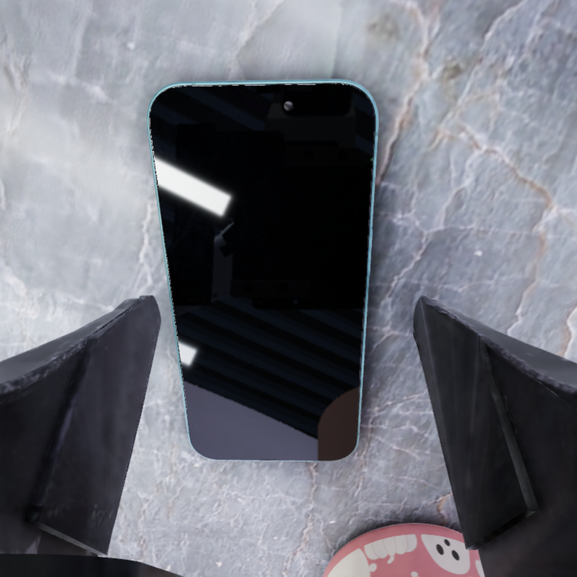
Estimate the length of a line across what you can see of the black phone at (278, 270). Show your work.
True span ≈ 7.0 cm
Opposite edges: (166, 270), (370, 270)
Apparent span = 370 - 166 = 204 px
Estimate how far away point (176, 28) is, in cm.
14.0
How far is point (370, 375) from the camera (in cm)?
18.7
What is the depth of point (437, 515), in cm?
21.6
